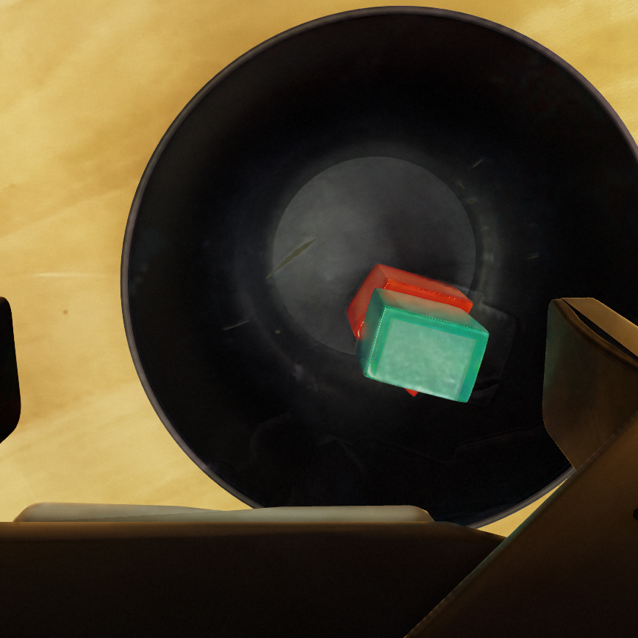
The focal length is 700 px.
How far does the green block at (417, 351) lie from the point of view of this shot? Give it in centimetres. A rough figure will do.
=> 21 centimetres
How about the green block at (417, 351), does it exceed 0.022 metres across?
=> yes
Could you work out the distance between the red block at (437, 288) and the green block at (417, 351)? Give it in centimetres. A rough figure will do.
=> 5 centimetres
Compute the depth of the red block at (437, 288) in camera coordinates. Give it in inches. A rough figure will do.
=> 10 inches
